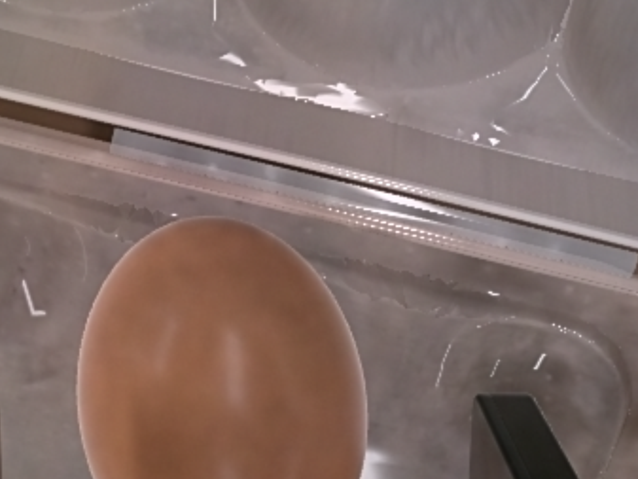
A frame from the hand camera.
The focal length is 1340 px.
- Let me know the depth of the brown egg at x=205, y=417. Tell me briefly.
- Roughly 18.0 centimeters.
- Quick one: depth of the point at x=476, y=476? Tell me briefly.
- The camera is 16.4 centimeters from the point at x=476, y=476.
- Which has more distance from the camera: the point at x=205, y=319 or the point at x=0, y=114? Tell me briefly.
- The farther one is the point at x=0, y=114.
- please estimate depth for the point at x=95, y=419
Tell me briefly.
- It's about 18.9 centimeters away.
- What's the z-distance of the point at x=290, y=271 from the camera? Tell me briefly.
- Roughly 18.9 centimeters from the viewpoint.
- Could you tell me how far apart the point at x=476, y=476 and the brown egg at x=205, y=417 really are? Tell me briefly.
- Straight line: 3.8 centimeters.
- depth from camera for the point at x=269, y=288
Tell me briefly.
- It's roughly 18.5 centimeters from the lens.
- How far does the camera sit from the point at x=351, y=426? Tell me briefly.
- About 19.3 centimeters.
